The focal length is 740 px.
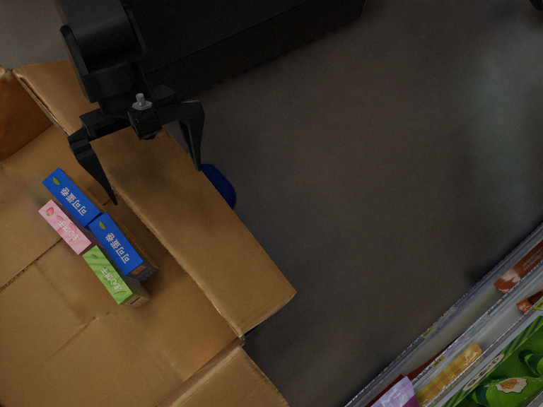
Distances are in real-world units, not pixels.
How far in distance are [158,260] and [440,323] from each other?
0.60 m

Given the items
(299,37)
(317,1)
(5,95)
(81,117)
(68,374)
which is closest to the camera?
(81,117)

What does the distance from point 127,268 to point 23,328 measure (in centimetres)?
24.9

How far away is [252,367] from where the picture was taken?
3.024 ft

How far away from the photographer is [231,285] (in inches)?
37.20

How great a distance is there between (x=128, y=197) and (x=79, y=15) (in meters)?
0.26

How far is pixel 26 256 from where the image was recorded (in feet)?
3.70

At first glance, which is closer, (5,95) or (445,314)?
(5,95)

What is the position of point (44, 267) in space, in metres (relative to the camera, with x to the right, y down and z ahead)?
(-0.344, 0.097, 1.126)

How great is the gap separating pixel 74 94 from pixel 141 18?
0.45 meters

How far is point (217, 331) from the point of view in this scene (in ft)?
3.65

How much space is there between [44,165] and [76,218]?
0.20m

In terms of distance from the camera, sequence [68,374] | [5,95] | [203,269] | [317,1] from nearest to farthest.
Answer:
[203,269]
[5,95]
[68,374]
[317,1]

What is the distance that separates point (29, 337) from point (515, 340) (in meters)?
0.69

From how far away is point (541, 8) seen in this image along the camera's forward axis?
2.917 feet

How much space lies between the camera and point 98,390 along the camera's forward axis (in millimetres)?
1097

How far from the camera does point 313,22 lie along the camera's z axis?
1520mm

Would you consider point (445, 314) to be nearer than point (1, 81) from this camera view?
No

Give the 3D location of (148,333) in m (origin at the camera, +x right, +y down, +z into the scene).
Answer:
(-0.184, 0.195, 1.111)

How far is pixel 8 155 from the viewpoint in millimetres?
1148

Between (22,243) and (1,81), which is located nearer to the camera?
(1,81)

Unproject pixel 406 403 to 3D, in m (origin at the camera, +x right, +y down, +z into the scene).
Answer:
(0.194, 0.286, 1.063)

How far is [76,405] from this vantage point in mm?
1093
